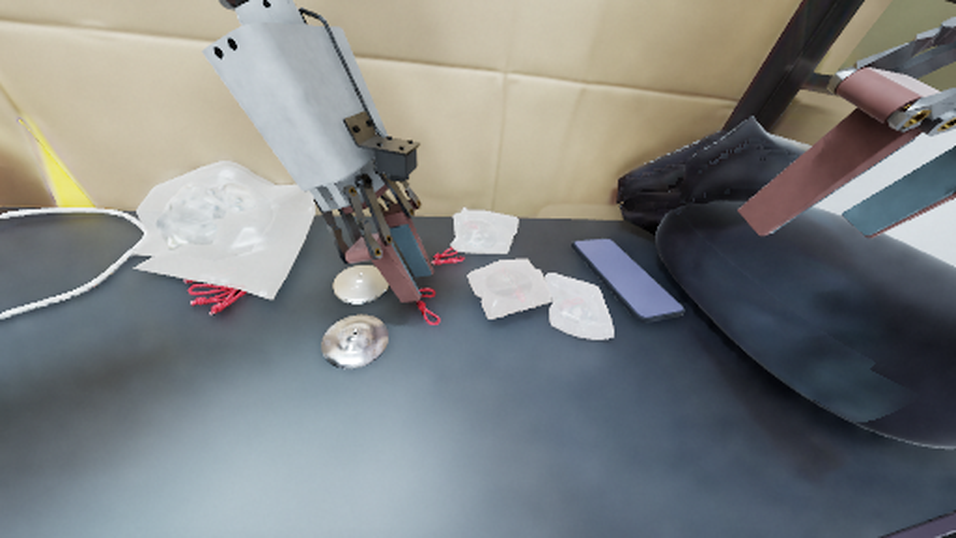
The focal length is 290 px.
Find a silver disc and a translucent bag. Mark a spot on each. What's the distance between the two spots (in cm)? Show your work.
Silver disc: pixel (351, 346), depth ≈ 23.4 cm
Translucent bag: pixel (577, 307), depth ≈ 28.1 cm
Gap across the image ≈ 20.2 cm
Depth gap = 28.1 - 23.4 = 4.7 cm
Distance = √(gap across the image² + depth gap²) = √(20.2² + 4.7²) = 20.7 cm
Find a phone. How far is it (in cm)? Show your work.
Location: (602, 253)
Opposite edges: (586, 240), (665, 319)
Size in the image = √((665 - 586)² + (319 - 240)²) = 112 px
True size ≈ 14.5 cm
Distance from the camera = focal length · true size / size in the image = 290 · 14.5 / 112 = 37.5 cm
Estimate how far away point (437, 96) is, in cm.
32.2
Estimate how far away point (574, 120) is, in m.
0.367
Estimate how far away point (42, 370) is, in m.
0.196
